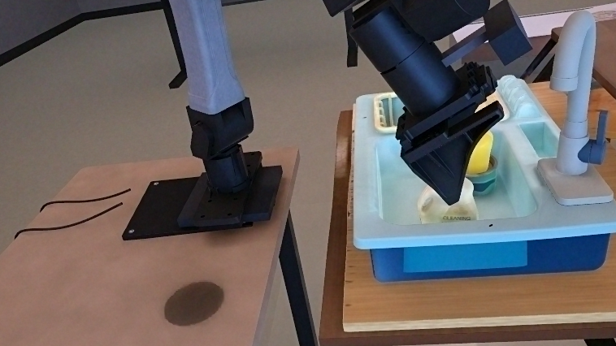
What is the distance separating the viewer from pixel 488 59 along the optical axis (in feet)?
7.598

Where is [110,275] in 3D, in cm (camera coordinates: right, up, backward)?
(-27.2, -14.2, -71.4)

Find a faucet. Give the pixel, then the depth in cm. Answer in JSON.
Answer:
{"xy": [578, 152], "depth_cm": 53.5}

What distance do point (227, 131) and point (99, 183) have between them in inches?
14.98

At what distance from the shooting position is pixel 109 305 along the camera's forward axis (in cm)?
66.0

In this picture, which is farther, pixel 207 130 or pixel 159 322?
pixel 207 130

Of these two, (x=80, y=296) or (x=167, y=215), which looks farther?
(x=167, y=215)

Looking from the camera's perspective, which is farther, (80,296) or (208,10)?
(80,296)

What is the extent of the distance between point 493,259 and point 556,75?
0.651 ft

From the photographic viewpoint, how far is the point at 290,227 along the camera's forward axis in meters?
1.008

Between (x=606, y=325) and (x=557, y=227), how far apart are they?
0.109m

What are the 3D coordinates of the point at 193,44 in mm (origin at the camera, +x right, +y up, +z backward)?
(-146, 165, -662)

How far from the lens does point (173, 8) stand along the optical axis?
0.654 metres

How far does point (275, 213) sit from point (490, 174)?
0.315m

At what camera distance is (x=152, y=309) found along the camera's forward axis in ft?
2.104

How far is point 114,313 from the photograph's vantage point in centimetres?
64.4

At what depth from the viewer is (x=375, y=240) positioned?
519 millimetres

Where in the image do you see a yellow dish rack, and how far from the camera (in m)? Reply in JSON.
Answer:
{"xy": [376, 112], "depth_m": 0.765}

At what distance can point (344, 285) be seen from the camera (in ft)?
1.989
